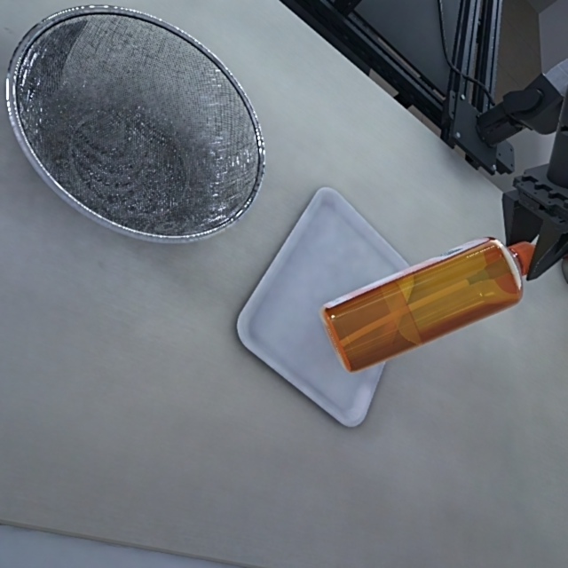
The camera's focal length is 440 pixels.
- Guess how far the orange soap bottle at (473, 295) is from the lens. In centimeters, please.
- about 43.1 cm
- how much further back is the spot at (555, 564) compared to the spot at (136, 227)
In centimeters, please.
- about 22.3 cm
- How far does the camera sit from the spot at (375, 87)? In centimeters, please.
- about 71.5 cm
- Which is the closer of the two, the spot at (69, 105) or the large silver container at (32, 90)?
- the large silver container at (32, 90)
